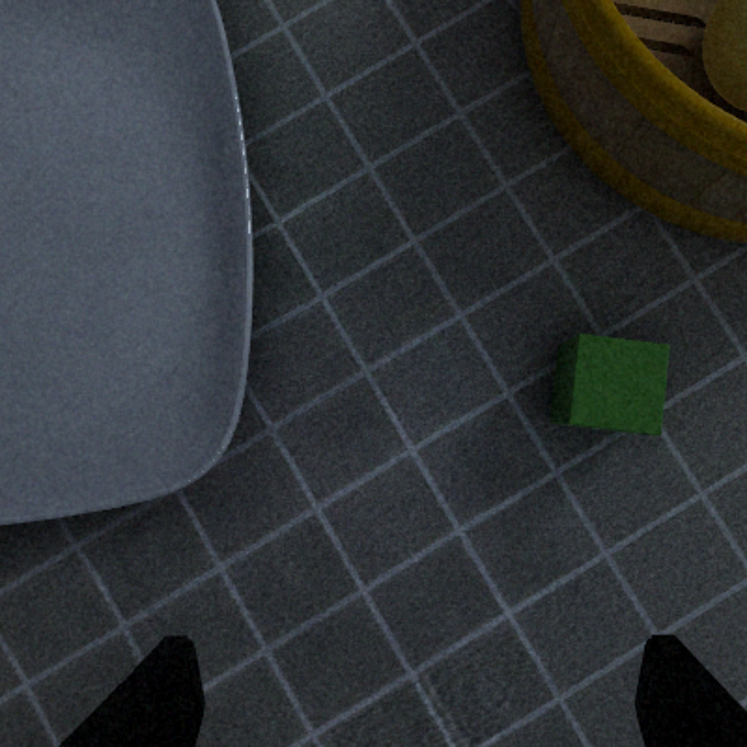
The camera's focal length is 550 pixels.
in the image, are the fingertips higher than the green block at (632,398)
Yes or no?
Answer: No.
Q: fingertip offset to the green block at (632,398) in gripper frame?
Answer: 0.077 m right; 0.021 m up; 0.098 m forward.
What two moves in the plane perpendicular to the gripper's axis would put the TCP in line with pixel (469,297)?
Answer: 0.021 m right; 0.047 m up.
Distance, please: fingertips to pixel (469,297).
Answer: 0.157 m.
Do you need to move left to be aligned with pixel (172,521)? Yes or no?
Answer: Yes.
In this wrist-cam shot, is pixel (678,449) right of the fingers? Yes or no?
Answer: Yes.
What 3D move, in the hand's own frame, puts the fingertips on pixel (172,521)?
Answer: 0.106 m left; 0.042 m down; 0.112 m forward.
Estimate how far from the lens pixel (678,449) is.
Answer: 0.233 m.
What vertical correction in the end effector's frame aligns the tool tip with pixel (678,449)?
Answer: 0.012 m down.
